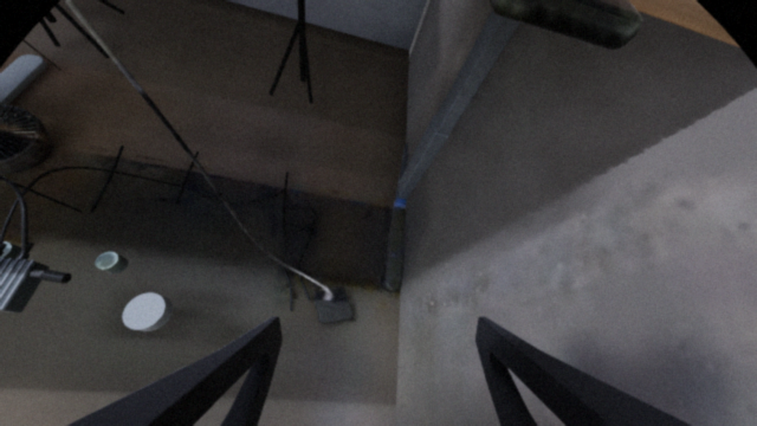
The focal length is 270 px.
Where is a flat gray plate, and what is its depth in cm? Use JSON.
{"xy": [334, 312], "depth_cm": 79.6}
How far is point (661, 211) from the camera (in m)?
0.234
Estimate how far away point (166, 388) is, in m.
0.066
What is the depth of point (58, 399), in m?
0.612
